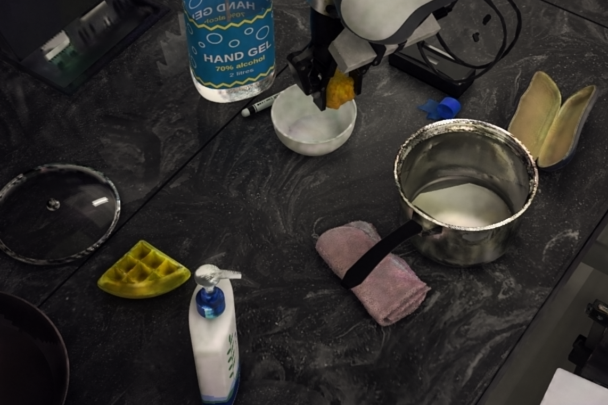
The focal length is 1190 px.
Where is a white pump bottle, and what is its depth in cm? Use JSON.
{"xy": [215, 388], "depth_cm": 130.2}
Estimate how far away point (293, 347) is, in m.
1.408
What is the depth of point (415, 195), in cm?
155.9
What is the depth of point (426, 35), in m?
1.399
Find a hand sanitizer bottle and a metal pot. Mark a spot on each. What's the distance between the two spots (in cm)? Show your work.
Hand sanitizer bottle: at (223, 39), depth ≈ 157.2 cm
Metal pot: at (474, 216), depth ≈ 153.6 cm
Difference in the image plane ≈ 40.3 cm
Depth difference = 157.2 - 153.6 = 3.6 cm
Total distance = √(difference in the image plane² + depth difference²) = √(40.3² + 3.6²) = 40.5 cm
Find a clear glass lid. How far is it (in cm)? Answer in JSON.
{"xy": [58, 214], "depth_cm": 150.5}
